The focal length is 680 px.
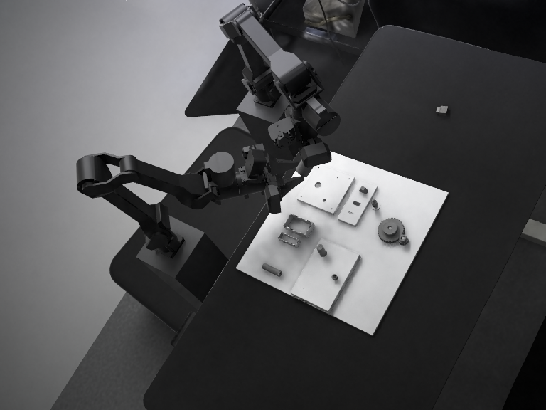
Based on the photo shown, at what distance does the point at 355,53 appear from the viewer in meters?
2.765

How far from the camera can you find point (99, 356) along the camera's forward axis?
8.487 feet

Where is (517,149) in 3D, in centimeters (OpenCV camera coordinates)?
(57.6, -13.0, 159.0)

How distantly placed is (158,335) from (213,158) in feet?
4.061

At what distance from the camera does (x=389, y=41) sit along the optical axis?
1860 mm

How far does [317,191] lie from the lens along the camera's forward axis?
5.533ft

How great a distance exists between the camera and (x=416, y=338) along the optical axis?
4.770 ft

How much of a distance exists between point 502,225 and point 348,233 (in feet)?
1.148

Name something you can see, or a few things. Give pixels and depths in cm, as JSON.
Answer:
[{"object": "white task board", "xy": [339, 211], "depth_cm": 165.0}, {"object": "large grey gear", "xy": [391, 222], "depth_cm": 157.1}]

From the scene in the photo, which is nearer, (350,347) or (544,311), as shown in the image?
(350,347)

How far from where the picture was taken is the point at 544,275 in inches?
87.50

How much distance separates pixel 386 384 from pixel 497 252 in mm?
379

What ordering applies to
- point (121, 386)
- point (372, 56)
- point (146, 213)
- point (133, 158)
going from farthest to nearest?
point (121, 386) → point (372, 56) → point (146, 213) → point (133, 158)

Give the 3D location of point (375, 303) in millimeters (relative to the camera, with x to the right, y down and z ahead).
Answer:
(228, 220, 1512)

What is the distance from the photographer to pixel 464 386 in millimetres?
2135

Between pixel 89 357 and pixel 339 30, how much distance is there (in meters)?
1.659

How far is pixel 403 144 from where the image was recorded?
1.691 m

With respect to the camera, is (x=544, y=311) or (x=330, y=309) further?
(x=544, y=311)
